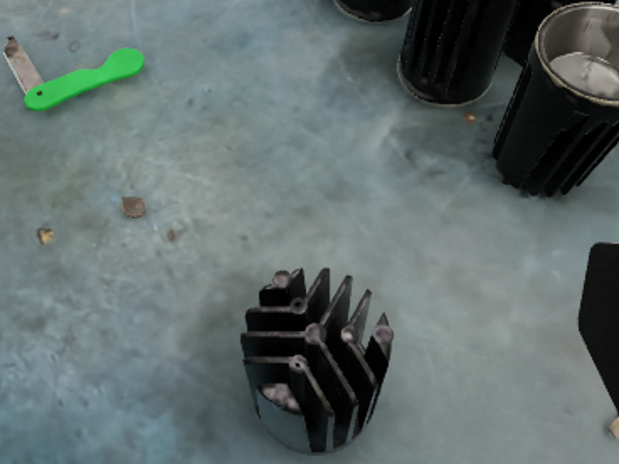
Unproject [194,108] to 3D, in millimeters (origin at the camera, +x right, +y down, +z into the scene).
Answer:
(-61, -65, 298)

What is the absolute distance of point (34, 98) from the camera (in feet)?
0.968

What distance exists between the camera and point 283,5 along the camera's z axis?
330mm

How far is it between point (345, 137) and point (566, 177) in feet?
0.333

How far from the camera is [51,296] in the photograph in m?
0.253

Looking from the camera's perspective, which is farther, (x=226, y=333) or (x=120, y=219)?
(x=120, y=219)

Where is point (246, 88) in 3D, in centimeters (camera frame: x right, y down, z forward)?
(-3.4, -7.7, 30.3)

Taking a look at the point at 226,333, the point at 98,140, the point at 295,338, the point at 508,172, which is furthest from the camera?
the point at 98,140

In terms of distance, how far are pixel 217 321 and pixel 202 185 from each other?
68 mm

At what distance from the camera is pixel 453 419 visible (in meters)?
0.233

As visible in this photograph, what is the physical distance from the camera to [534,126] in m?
0.235

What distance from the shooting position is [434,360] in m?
0.242

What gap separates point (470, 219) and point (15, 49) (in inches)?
10.22

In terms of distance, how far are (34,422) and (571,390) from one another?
0.692ft

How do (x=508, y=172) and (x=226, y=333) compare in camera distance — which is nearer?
(x=226, y=333)

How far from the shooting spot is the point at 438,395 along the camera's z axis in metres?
0.236

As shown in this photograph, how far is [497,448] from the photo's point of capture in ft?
0.749

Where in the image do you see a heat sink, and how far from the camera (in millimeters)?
(584, 86), 233 millimeters
